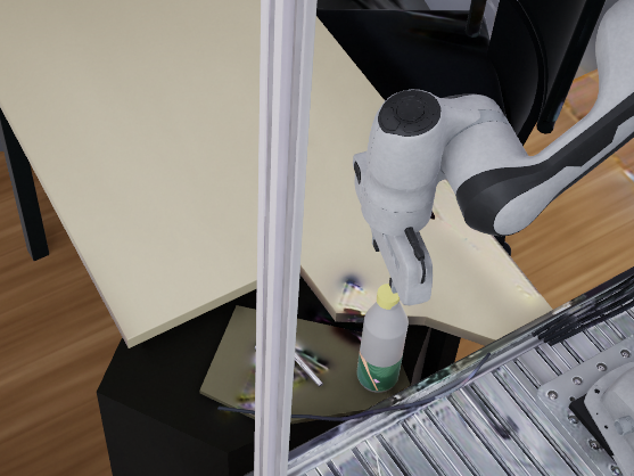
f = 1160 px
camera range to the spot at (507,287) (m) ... 1.8
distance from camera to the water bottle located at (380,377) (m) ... 1.7
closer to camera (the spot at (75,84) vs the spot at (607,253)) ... spot at (75,84)
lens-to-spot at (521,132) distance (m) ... 2.2
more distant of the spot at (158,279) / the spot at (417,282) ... spot at (158,279)
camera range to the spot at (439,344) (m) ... 1.9
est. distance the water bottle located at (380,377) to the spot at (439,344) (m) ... 0.2
